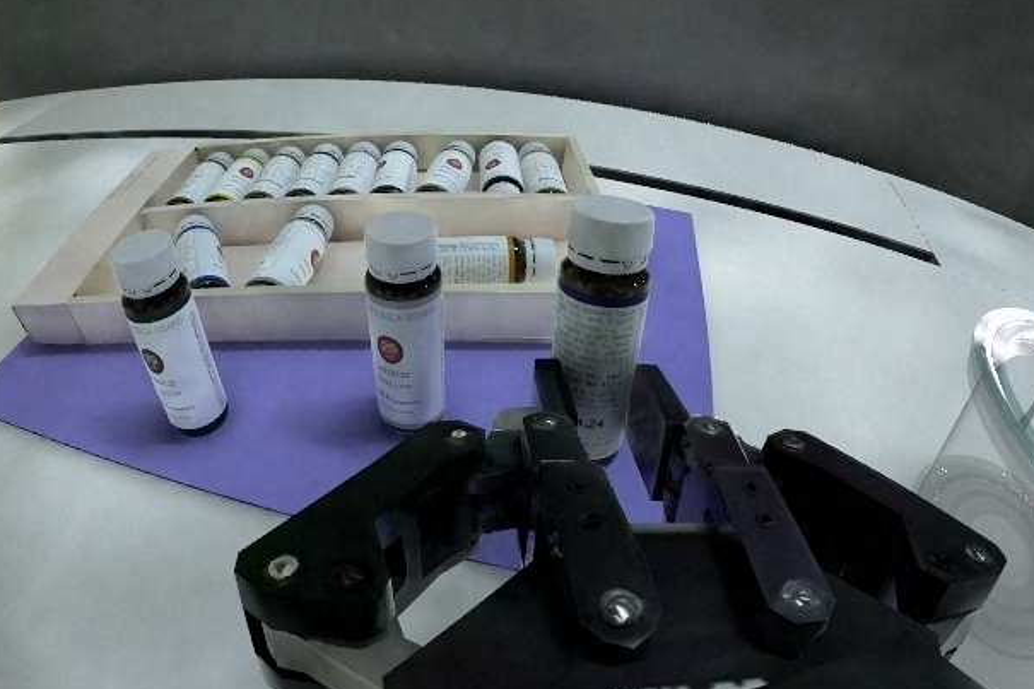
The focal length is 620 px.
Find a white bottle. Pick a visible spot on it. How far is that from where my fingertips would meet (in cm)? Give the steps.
Where the fingertips would meet: at (592, 393), depth ≈ 17.1 cm
White bottle: at (412, 392), depth ≈ 20.6 cm
Forward = object depth − fingertip depth = 20.6 − 17.1 = 3.5 cm
Right of the fingertips ≈ -5.3 cm
Down from the fingertips ≈ -0.1 cm
Distance = √(forward² + right² + down²) = √(3.5² + (-5.3)² + (-0.1)²) = 6.4 cm
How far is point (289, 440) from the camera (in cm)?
22.0
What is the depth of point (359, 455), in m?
0.215
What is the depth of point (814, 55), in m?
0.426
